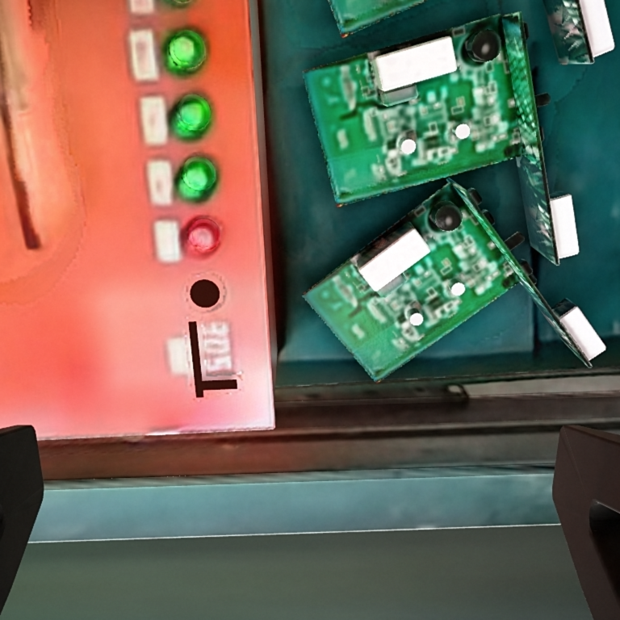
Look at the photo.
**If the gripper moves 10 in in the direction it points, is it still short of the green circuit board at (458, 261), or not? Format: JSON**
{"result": false}

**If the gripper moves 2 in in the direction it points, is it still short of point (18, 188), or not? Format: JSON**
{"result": true}

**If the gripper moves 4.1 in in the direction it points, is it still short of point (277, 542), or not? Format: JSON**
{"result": true}

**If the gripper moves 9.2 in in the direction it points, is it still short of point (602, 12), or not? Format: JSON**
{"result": false}

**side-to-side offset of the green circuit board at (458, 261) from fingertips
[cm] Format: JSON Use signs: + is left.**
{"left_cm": -6.9}

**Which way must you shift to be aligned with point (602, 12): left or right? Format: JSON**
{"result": "right"}

